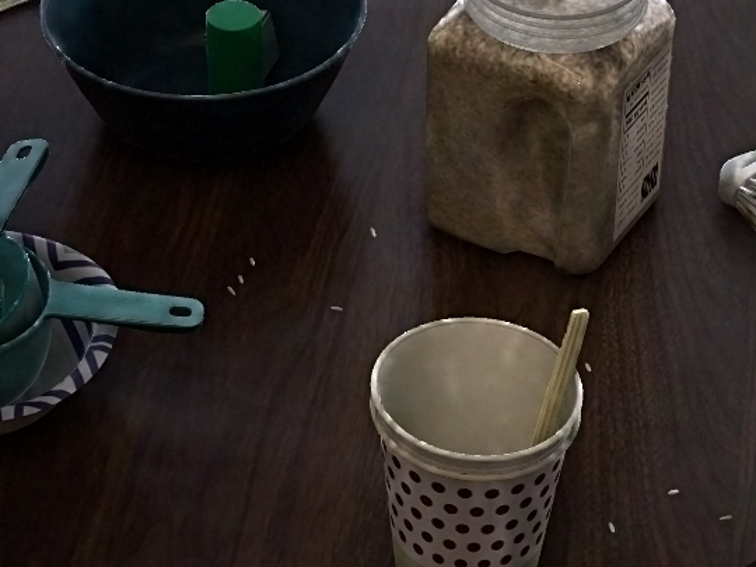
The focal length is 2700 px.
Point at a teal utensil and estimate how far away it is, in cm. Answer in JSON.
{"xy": [136, 311], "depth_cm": 128.0}
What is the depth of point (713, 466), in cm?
128.4
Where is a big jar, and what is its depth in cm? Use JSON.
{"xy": [563, 172], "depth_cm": 135.9}
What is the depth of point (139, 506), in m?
1.257
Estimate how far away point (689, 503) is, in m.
1.265
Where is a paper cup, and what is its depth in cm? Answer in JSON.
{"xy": [448, 378], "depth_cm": 118.7}
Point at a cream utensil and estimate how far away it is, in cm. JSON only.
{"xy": [564, 367], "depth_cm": 113.8}
